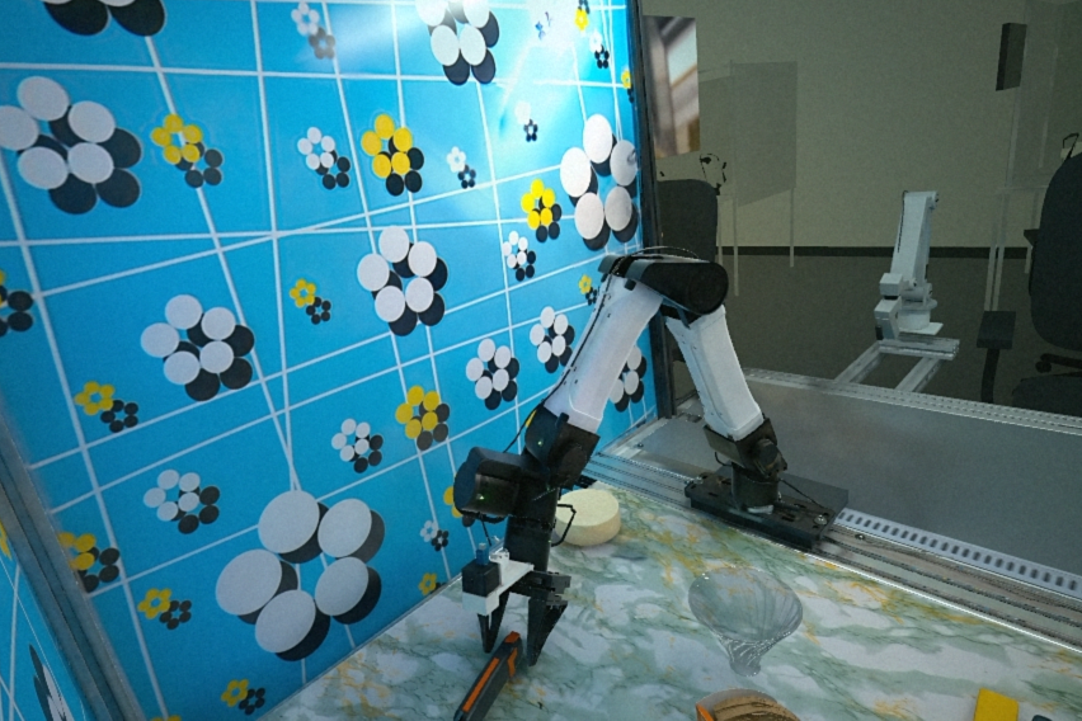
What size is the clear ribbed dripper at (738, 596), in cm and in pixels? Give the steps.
Real size: about 10.0 cm
Edge pixels: (718, 567), (774, 646)
Apparent size = sqrt((774 - 718)^2 + (646 - 567)^2) = 97 px
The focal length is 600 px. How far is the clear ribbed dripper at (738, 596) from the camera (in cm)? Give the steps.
Depth = focal length * real size / apparent size = 600 * 10.0 / 97 = 61.9 cm
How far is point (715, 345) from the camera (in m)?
0.75
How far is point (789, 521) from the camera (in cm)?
83.2
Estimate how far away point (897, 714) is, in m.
0.57
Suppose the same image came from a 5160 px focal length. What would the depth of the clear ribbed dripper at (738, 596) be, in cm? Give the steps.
Depth = focal length * real size / apparent size = 5160 * 10.0 / 97 = 532.0 cm
